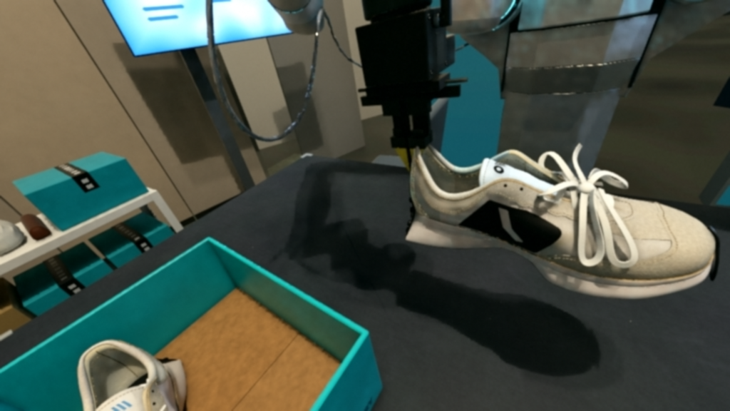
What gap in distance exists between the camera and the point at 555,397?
1.061ft

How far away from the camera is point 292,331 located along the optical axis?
0.444m

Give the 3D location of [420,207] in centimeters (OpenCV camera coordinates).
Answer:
(7.1, 0.2, 33.0)

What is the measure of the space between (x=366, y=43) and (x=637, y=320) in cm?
54.3

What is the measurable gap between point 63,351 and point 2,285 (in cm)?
124.2

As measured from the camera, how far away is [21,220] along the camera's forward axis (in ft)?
3.363

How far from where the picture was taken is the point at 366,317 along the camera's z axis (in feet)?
1.487

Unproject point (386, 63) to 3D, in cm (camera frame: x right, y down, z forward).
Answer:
(2.2, -14.4, 25.9)

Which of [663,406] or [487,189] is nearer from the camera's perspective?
[487,189]

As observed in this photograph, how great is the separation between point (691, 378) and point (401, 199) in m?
0.574

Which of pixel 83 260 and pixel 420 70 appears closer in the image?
pixel 420 70

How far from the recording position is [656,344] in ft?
1.162

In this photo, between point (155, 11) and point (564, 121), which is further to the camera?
point (155, 11)

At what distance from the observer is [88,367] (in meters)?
0.323

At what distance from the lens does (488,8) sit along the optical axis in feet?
1.666

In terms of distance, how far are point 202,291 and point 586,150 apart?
3.526ft

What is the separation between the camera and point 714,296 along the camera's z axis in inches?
15.57

